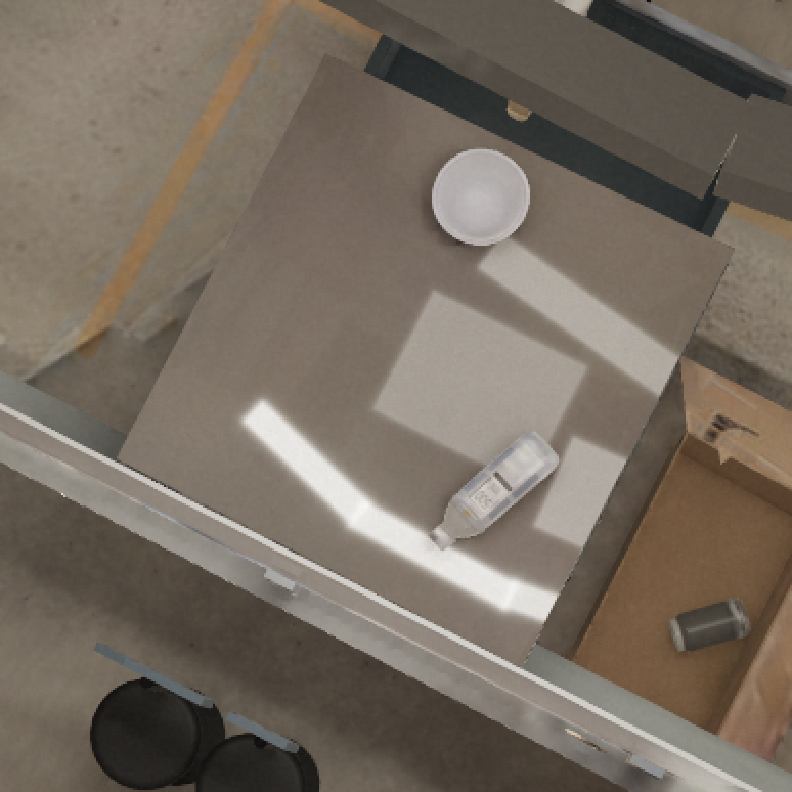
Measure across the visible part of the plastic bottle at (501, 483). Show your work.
Physical size ≈ 20.1 cm
Opposite edges: (434, 543), (547, 444)
Apparent size = √((547 - 434)² + (543 - 444)²) = 150 px
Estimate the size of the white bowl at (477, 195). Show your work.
Physical size ≈ 13.1 cm
Opposite edges: (447, 231), (515, 162)
Apparent size = √((515 - 447)² + (231 - 162)²) = 97 px
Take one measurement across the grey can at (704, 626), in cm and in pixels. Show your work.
Physical size ≈ 12.5 cm
Opposite edges: (672, 636), (746, 615)
Apparent size = √((746 - 672)² + (636 - 615)²) = 77 px
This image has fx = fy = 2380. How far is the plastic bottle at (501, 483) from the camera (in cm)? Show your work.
Distance from the camera = focal length · physical size / apparent size = 2380 · 20.1 / 150 = 318.9 cm
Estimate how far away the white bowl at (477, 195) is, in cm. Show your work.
Distance from the camera = focal length · physical size / apparent size = 2380 · 13.1 / 97 = 321.4 cm
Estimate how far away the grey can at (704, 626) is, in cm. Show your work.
Distance from the camera = focal length · physical size / apparent size = 2380 · 12.5 / 77 = 386.4 cm
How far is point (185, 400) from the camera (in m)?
3.255
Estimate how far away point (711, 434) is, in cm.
377.6
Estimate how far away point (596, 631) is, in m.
3.936
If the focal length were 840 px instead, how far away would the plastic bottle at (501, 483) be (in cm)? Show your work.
Distance from the camera = focal length · physical size / apparent size = 840 · 20.1 / 150 = 112.6 cm
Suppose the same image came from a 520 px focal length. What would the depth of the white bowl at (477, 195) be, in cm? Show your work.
Distance from the camera = focal length · physical size / apparent size = 520 · 13.1 / 97 = 70.2 cm
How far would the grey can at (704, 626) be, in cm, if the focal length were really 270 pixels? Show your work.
Distance from the camera = focal length · physical size / apparent size = 270 · 12.5 / 77 = 43.8 cm
